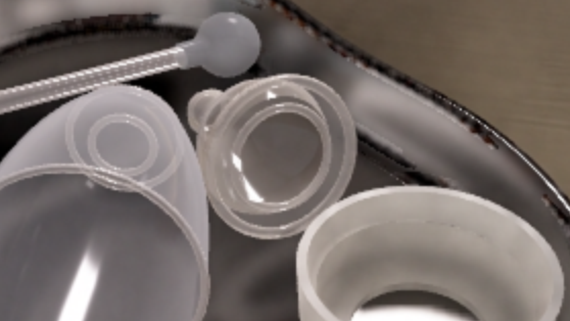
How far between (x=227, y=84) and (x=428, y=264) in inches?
3.48

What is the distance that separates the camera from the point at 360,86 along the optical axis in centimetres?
28.5

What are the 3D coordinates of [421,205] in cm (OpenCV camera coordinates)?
(2.9, 0.9, 23.8)

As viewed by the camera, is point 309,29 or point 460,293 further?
point 309,29

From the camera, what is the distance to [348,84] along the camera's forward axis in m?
0.29

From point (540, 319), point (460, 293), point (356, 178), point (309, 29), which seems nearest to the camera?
point (540, 319)

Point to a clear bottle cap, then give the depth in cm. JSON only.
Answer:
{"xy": [117, 217], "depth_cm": 25.3}

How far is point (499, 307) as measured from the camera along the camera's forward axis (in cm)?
23.3

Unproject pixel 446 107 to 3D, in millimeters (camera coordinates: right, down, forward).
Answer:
(38, -13, 269)

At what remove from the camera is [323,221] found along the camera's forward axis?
22.7cm

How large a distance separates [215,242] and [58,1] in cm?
10.6

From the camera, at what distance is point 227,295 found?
0.24 metres

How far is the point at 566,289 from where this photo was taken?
0.23m

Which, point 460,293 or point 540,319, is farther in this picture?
point 460,293

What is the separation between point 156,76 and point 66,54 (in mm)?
28

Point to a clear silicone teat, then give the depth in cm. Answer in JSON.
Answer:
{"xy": [303, 162], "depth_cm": 26.7}

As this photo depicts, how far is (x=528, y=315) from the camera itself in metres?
0.23

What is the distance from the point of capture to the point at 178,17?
1.071ft

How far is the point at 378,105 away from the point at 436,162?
22mm

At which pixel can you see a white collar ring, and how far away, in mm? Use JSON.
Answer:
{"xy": [519, 303], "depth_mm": 231}
